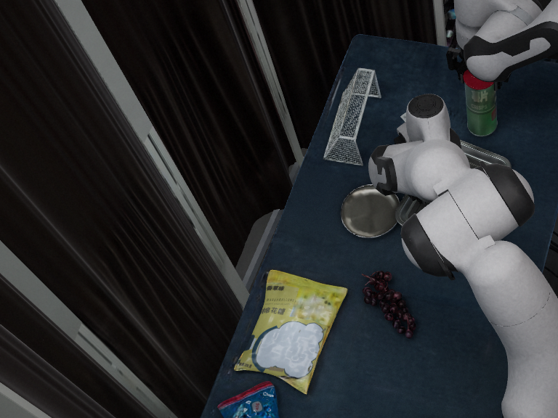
Measured from the camera, the spot at (455,265) is 5.0 ft away.
The range from the camera to the yellow snack bag at (306,304) is 7.0 ft.
Behind the spot at (540,329), at a greater camera distance, sits the white mesh rack at (338,130), by 2.5 ft.
Between the spot at (410,188) and the spot at (314,203), the one that lies farther from the camera is the spot at (314,203).
The spot at (357,147) is at a depth of 7.4 ft.
